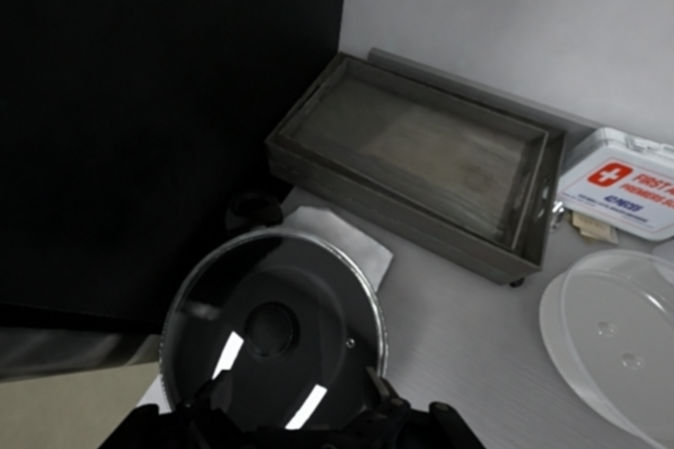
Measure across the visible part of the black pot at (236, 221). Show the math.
Actual size ≈ 8.0 cm
Edges: (223, 217), (279, 204)
Apparent size = √((279 - 223)² + (217 - 204)²) = 57 px
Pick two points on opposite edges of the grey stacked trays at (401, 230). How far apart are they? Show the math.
Actual size ≈ 45.5 cm
Edges: (268, 166), (510, 282)
Apparent size = √((510 - 268)² + (282 - 166)²) = 268 px
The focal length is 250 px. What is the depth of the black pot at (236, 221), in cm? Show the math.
Distance = focal length · actual size / apparent size = 250 · 8.0 / 57 = 35.1 cm
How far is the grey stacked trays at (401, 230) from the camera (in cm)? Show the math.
Distance = focal length · actual size / apparent size = 250 · 45.5 / 268 = 42.4 cm
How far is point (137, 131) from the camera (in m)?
0.240
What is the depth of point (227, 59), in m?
0.295
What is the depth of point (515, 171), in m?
0.447
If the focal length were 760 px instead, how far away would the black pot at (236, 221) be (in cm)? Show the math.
Distance = focal length · actual size / apparent size = 760 · 8.0 / 57 = 106.7 cm
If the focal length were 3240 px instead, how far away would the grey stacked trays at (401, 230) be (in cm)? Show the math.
Distance = focal length · actual size / apparent size = 3240 · 45.5 / 268 = 550.1 cm
